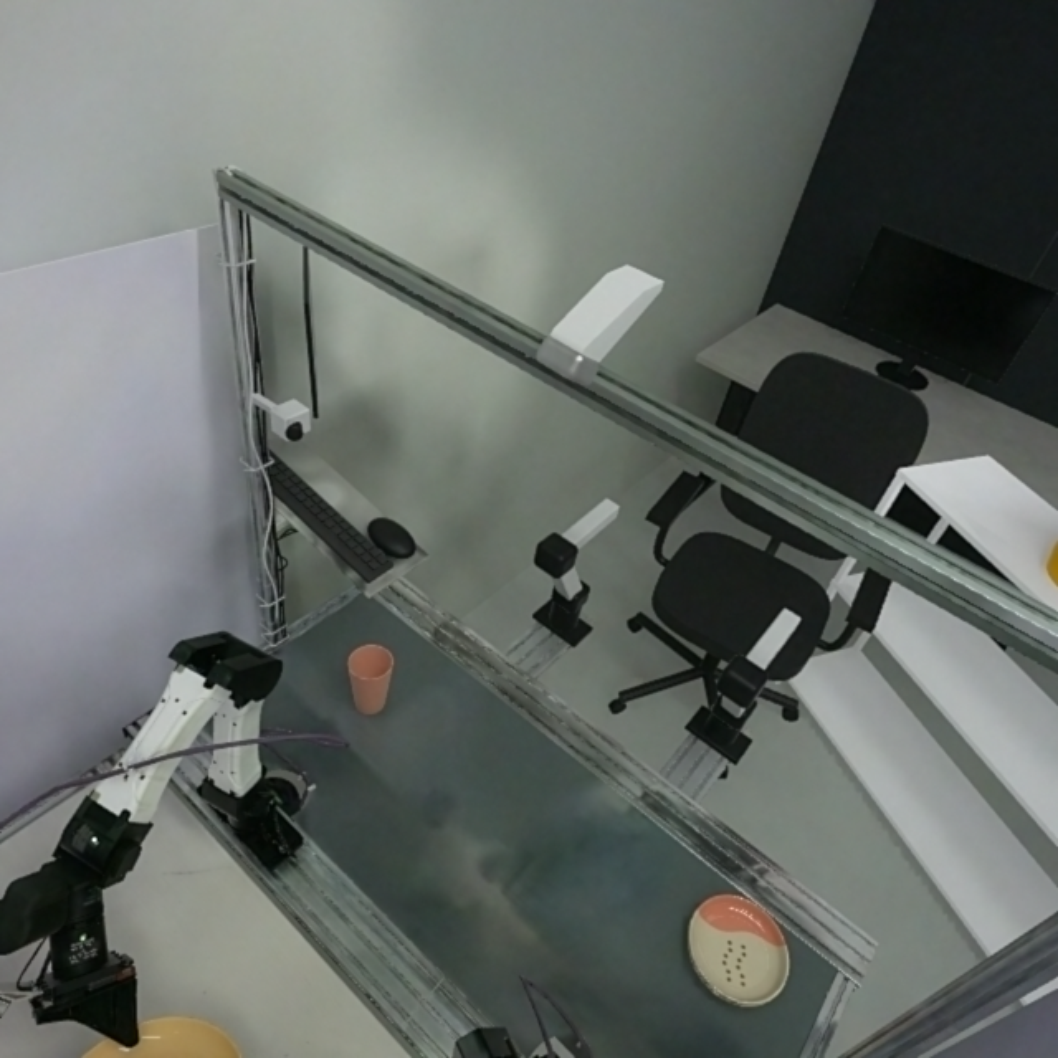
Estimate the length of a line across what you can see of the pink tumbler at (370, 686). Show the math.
True size ≈ 13.4 cm
Opposite edges: (370, 644), (370, 713)
Size in the image = 713 - 644 = 69 px
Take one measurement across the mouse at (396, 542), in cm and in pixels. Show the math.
True size ≈ 9.9 cm
Opposite edges: (372, 519), (410, 556)
Size in the image = sqrt((410 - 372)^2 + (556 - 519)^2) = 53 px
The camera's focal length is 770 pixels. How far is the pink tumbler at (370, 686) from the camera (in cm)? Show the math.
Depth = focal length * true size / size in the image = 770 * 13.4 / 69 = 149.5 cm
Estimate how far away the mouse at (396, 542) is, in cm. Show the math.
Depth = focal length * true size / size in the image = 770 * 9.9 / 53 = 143.8 cm
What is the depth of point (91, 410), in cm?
100.4
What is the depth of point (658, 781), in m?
1.455
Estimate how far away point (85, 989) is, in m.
0.867
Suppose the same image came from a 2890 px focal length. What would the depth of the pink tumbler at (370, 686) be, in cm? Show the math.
Depth = focal length * true size / size in the image = 2890 * 13.4 / 69 = 561.2 cm
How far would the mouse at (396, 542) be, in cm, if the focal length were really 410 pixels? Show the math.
Depth = focal length * true size / size in the image = 410 * 9.9 / 53 = 76.6 cm
